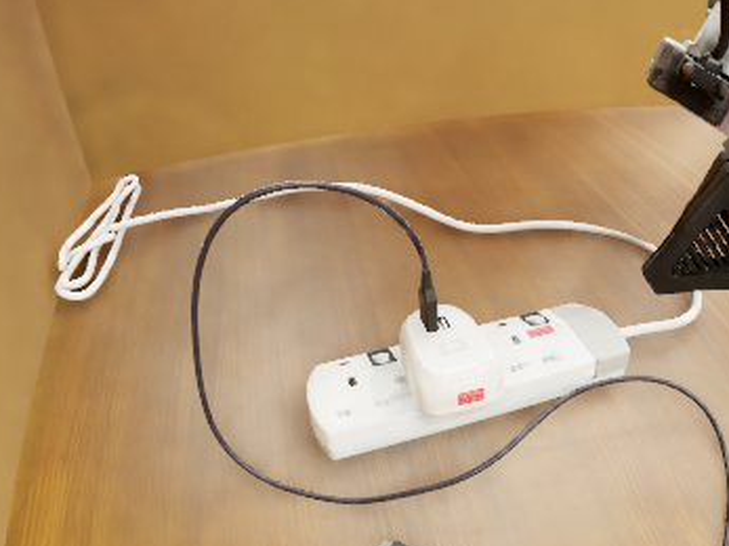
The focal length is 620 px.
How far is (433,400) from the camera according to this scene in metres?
0.32

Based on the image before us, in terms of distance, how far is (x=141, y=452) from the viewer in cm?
36.3

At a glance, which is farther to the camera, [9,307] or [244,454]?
[9,307]

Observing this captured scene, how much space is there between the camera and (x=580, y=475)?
1.068 feet

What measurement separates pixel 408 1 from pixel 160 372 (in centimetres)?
49.7

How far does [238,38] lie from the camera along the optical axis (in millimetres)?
657

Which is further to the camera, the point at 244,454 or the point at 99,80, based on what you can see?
the point at 99,80

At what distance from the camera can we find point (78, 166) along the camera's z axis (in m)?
0.66

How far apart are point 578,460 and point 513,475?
1.62 inches

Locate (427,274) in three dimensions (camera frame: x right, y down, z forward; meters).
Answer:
(0.033, 0.000, 0.323)

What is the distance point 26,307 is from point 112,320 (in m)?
0.07

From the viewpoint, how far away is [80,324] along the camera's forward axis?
478 mm

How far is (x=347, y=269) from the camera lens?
50.7 cm

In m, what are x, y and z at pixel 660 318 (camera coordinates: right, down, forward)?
(0.223, 0.029, 0.432)

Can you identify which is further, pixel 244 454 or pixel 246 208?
pixel 246 208

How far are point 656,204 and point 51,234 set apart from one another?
1.908 feet

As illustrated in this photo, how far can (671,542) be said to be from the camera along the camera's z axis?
282 mm
